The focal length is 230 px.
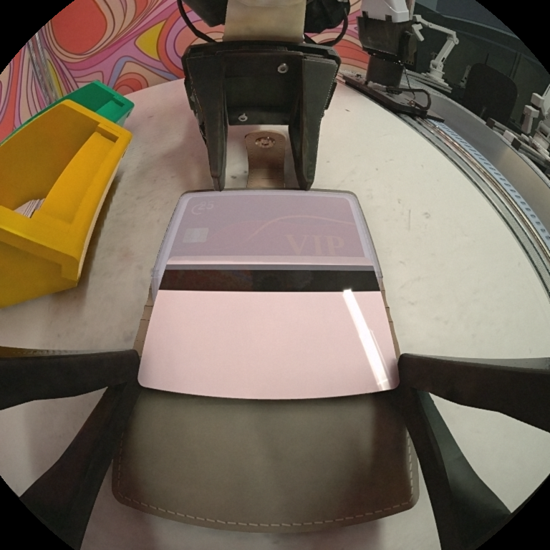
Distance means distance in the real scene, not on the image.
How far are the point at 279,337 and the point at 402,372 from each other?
0.042 m

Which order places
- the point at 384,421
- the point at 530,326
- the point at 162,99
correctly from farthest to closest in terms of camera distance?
the point at 162,99 > the point at 530,326 > the point at 384,421

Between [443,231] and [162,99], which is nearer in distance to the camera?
[443,231]

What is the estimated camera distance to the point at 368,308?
0.260 ft

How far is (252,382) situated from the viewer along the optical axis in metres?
0.064

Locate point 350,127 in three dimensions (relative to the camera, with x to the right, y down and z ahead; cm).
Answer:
(7.5, -14.7, 19.3)

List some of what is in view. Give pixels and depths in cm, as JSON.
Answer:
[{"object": "pink card", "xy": [192, 325], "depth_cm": 7.5}]

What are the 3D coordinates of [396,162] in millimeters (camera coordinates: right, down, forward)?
(100, -92, 160)

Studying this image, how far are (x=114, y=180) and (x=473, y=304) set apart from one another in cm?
25.8

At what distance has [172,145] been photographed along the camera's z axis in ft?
0.561

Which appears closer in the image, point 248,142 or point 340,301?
point 340,301

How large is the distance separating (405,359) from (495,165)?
0.387 m

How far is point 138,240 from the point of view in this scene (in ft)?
0.369

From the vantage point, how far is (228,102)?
0.132 m

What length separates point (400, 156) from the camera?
16.8 cm

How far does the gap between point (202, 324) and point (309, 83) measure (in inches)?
5.09

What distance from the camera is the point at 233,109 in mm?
137

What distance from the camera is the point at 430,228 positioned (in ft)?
0.396
